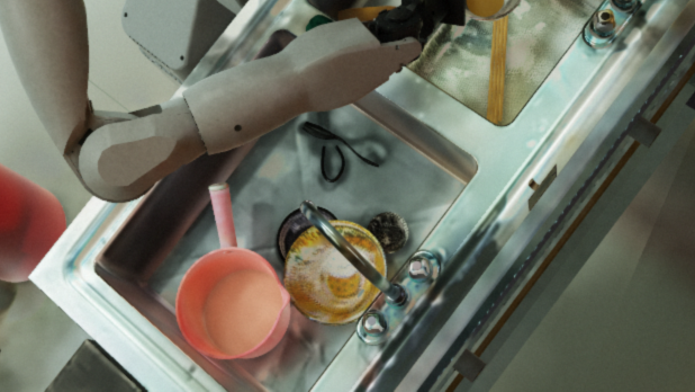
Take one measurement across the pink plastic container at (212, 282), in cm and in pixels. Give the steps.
Actual span ≈ 16.0 cm
Endpoints: (175, 304), (260, 256)
Apparent span = √((260 - 175)² + (304 - 256)²) = 98 px
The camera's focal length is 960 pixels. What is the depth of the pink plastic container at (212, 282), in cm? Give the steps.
Depth = focal length · actual span / apparent span = 960 · 16.0 / 98 = 156.7 cm
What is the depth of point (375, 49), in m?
1.318
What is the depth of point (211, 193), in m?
1.562
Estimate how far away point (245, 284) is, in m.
1.646
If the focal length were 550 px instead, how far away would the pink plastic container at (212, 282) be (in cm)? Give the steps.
Depth = focal length · actual span / apparent span = 550 · 16.0 / 98 = 89.8 cm
